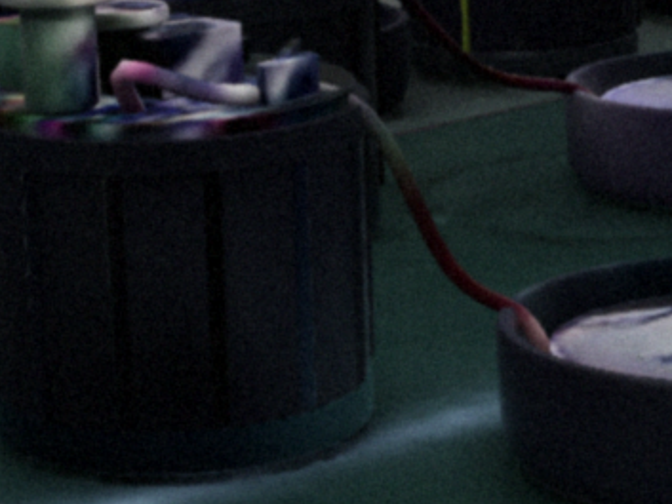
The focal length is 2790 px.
<question>Which is closer: the surface at (488, 430), the surface at (436, 288)? Reply in plain English.</question>
<answer>The surface at (488, 430) sits closer.</answer>
<question>What distance is the surface at (286, 364) from the camera at? Reply in plain English.</question>
<answer>It's about 38.3cm away.</answer>
<question>Could you work out the distance between the surface at (488, 430) and the surface at (206, 324)? Reply in plain English.</question>
<answer>Roughly 4.9cm in a straight line.</answer>
<question>I'd like the distance from the camera to the surface at (522, 442). Reply in plain English.</question>
<answer>About 37.3cm.</answer>
<question>For this image, determine the depth of the surface at (206, 324). Reply in plain English.</question>
<answer>Its depth is about 37.7cm.</answer>
